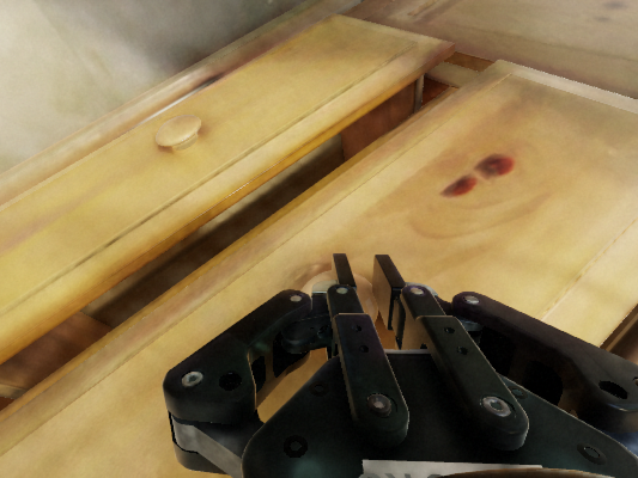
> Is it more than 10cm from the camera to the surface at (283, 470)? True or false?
False
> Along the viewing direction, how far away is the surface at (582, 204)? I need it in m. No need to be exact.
0.20m
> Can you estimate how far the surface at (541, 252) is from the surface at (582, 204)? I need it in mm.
44mm
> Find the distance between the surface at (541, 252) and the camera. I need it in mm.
187mm
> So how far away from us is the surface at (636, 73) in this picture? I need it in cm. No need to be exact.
30cm
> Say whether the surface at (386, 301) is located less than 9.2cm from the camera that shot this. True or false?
False
